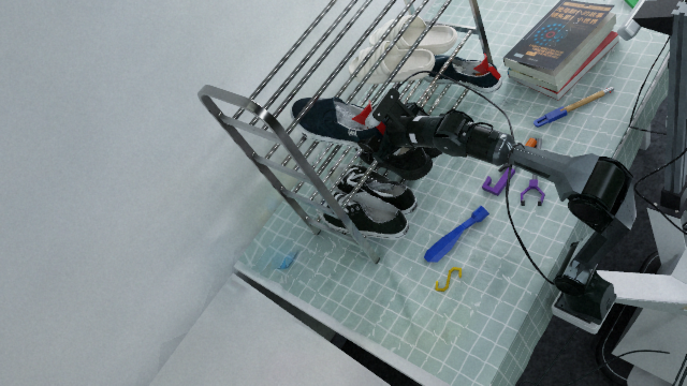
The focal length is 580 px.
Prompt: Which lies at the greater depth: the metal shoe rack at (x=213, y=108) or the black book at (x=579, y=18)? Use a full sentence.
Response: For the metal shoe rack at (x=213, y=108) versus the black book at (x=579, y=18), the deeper object is the black book.

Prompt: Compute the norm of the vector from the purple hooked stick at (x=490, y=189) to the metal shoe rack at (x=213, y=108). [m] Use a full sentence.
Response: From the purple hooked stick at (x=490, y=189) to the metal shoe rack at (x=213, y=108) it is 0.72 metres.

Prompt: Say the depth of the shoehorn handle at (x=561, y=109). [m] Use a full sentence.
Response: As far as I can tell, the shoehorn handle at (x=561, y=109) is 1.54 metres from the camera.

